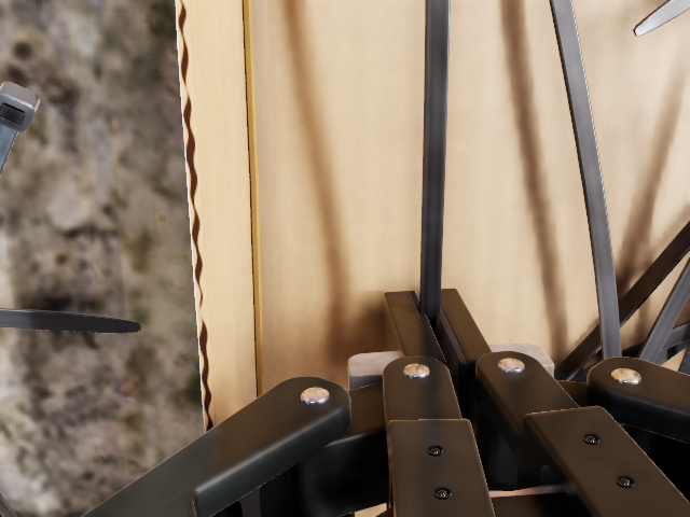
**Question:** Depth of point [145, 346] from the viewer?
**Answer:** I'd say 0.178 meters.

**Question:** Can you tell how much farther the camera is from the black plastic straps @ [53, 322] than from point [530, 408]?
**Answer:** About 0.054 meters further away.

**Question:** Could you work out the distance between the zip tie @ [432, 26] and the black plastic straps @ [53, 322]?
**Answer:** Best guess: 0.107 meters.

